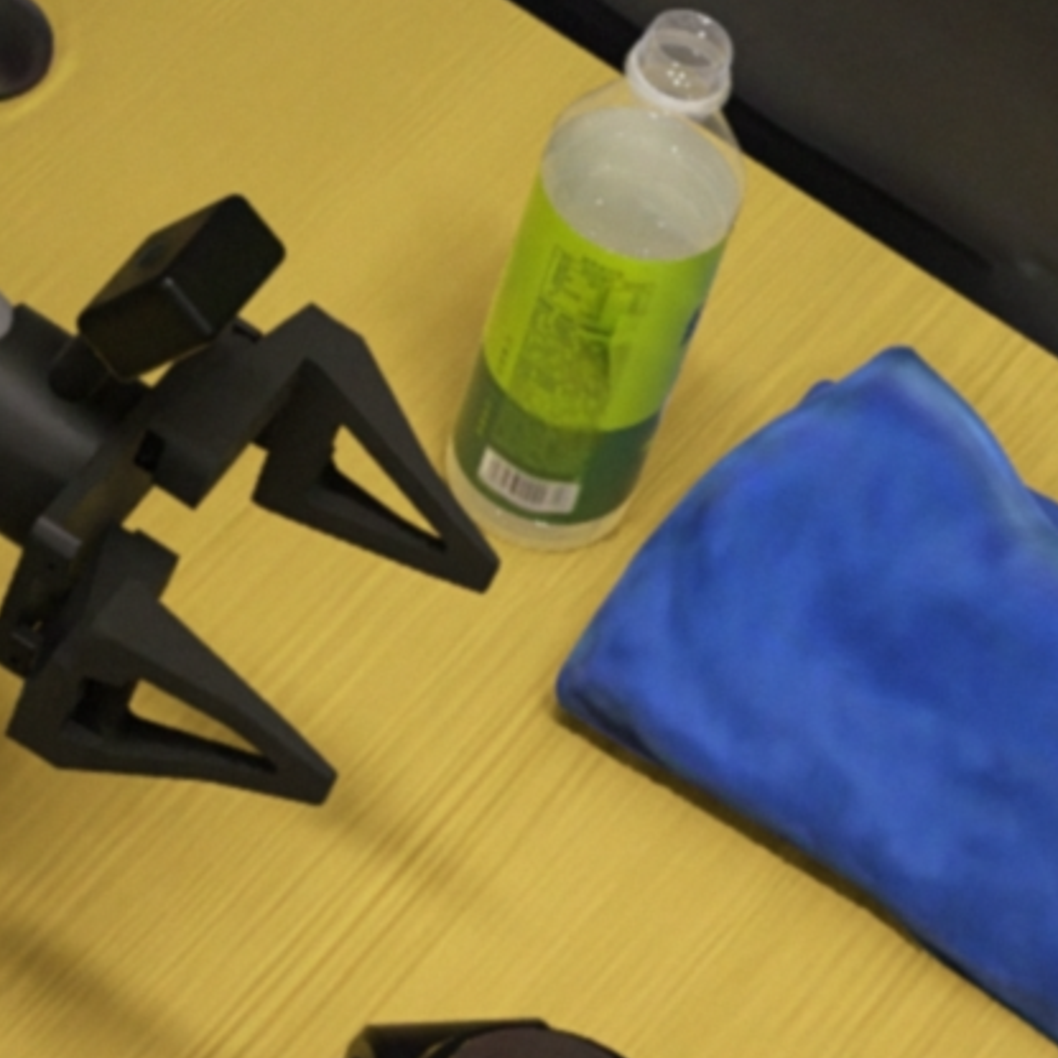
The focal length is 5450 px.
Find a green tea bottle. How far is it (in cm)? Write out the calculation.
Position in the image: (646, 286)
Endpoints: (510, 245), (701, 311)
Size in pixels = sqrt((701 - 510)^2 + (311 - 245)^2) = 202 px
Real size: about 6.3 cm
Distance = focal length * real size / size in pixels = 5450 * 6.3 / 202 = 170.0 cm
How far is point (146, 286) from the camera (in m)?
1.399
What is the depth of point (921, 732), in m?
1.722
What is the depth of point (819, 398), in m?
1.812
